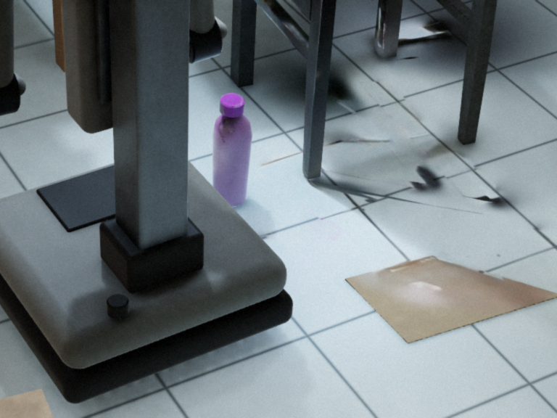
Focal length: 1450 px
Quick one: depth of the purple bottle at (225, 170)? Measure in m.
3.14
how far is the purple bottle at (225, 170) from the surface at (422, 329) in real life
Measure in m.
0.56
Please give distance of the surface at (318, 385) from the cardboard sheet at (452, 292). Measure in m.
0.40
